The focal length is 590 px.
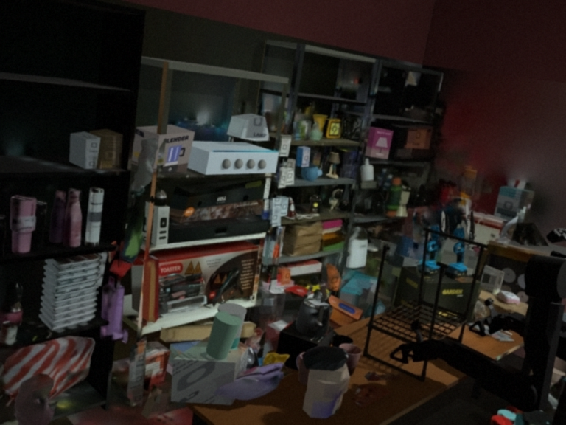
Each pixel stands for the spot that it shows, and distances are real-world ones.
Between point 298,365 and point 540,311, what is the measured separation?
2.829ft

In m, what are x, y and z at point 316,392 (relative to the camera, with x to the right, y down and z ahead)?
(0.113, 0.602, 1.981)

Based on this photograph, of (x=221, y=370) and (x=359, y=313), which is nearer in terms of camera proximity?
(x=221, y=370)

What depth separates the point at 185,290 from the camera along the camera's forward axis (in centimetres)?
315.3

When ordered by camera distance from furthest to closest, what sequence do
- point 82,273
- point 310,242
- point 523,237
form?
point 310,242 > point 523,237 > point 82,273

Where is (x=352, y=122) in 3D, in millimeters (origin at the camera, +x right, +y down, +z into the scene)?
(473, -608, 4007)

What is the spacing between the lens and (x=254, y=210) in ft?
10.904

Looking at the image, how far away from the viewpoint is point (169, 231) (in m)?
2.912

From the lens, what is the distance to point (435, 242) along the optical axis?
288.0 centimetres

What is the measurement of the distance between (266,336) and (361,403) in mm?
1574

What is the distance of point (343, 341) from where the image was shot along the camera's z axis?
2.409 metres

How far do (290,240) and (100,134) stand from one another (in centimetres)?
151.8

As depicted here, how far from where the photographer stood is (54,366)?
269.1cm

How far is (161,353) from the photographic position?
3.054 m

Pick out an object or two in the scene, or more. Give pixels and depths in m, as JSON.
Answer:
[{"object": "green tumbler", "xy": [227, 322], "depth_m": 1.889}, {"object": "long carton", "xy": [178, 336], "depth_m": 3.084}, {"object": "dark purple bottle", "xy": [55, 223], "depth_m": 2.619}]

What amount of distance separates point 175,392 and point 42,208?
3.644ft

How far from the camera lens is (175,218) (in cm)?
300.6

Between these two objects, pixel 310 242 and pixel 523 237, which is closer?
pixel 523 237
